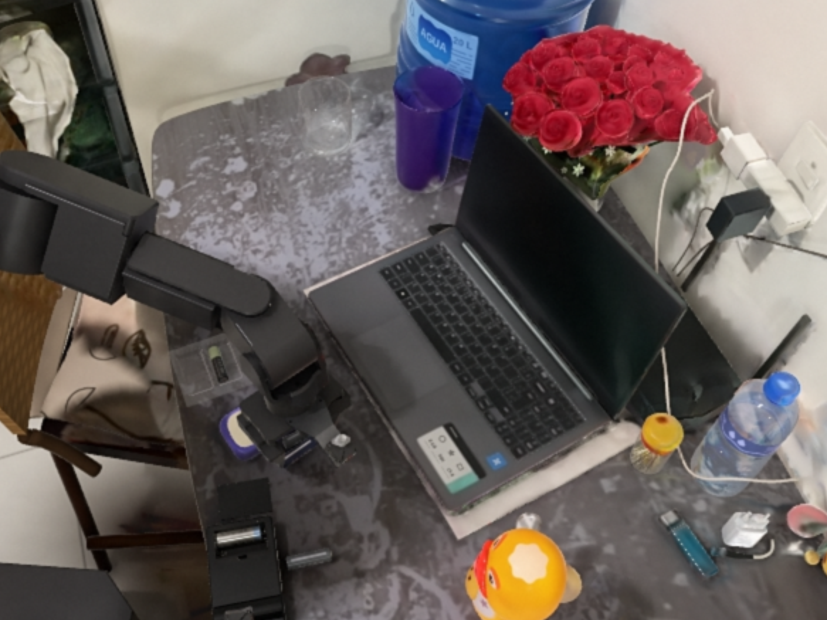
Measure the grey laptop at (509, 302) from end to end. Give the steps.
True span ≈ 35.4 cm
Edge pixels: (387, 422), (599, 214)
Span in the image = √((599 - 387)² + (422 - 214)²) = 297 px
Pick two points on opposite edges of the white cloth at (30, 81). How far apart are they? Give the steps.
True span ≈ 20.6 cm
Edge pixels: (2, 44), (66, 127)
Span in the image = √((66 - 2)² + (127 - 44)²) = 105 px
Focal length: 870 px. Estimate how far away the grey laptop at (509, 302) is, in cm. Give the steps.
Distance = focal length × true span / span in the image = 870 × 35.4 / 297 = 103.7 cm
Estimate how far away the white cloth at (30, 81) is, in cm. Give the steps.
Distance = focal length × true span / span in the image = 870 × 20.6 / 105 = 170.7 cm
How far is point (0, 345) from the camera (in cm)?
128.9
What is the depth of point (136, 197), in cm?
91.8
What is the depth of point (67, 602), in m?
1.442
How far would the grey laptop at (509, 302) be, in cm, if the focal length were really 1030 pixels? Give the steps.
Distance = focal length × true span / span in the image = 1030 × 35.4 / 297 = 122.8 cm
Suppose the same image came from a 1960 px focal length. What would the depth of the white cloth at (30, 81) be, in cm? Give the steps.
Distance = focal length × true span / span in the image = 1960 × 20.6 / 105 = 384.5 cm
